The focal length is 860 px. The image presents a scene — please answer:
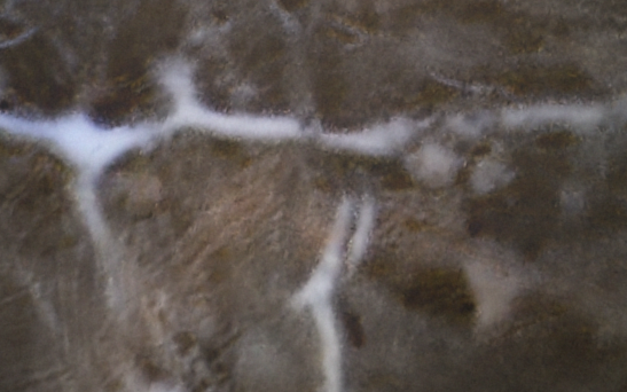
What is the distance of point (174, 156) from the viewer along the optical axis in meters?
0.211

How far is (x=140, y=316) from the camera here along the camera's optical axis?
20.3 cm

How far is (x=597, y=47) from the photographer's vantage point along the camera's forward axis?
0.700 feet

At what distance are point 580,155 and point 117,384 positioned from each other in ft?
0.403

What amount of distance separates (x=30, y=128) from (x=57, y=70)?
0.017m

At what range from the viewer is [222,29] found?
219mm

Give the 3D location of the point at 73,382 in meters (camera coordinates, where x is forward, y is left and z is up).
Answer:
(0.200, 0.056, -0.044)

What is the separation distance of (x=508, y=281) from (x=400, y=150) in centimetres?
4.0

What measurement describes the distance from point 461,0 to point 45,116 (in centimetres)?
10.8

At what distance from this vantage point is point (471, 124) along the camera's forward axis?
0.210 m

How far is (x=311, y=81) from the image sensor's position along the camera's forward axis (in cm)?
21.4

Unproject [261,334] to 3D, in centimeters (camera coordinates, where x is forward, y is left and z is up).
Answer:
(20.1, 1.2, -3.3)

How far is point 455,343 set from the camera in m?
0.198

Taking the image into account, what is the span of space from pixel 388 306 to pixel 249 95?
0.062 metres

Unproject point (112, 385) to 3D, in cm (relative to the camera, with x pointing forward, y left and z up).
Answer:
(19.9, 4.7, -4.5)

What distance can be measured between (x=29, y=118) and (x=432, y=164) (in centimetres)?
10.1

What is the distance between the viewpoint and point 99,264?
206mm

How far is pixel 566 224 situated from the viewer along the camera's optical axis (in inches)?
8.02
